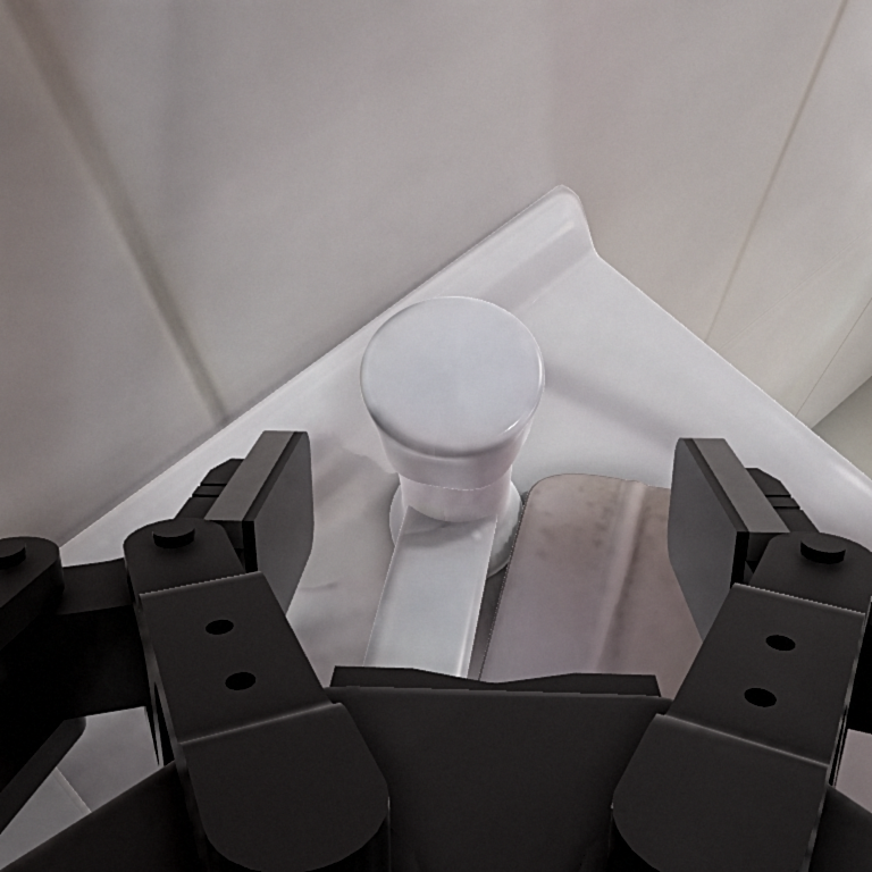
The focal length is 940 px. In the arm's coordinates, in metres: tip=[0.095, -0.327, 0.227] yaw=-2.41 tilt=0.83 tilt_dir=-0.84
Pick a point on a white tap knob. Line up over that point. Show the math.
White tap knob: at (458, 351)
Spot straight below the gripper: (481, 677)
Offset right in the picture ≈ -0.007 m
Offset up in the picture ≈ 0.046 m
Picture right, in the arm's axes = (cos(yaw), sin(yaw)) = (cos(-2.41), sin(-2.41)) = (-0.744, -0.668)
Picture up, in the arm's axes = (-sin(yaw), cos(yaw)) = (0.668, -0.744)
Move = offset right × picture right + offset up × picture up = -0.007 × (-0.744, -0.668) + 0.046 × (0.668, -0.744) = (0.036, -0.030) m
New position = tip + move = (0.095, -0.327) + (0.036, -0.030) = (0.131, -0.357) m
Distance to move = √(0.036² + (-0.030)²) = 0.047 m
Lined up to begin with (within 0.02 m)? 0.047 ≥ 0.02, so no
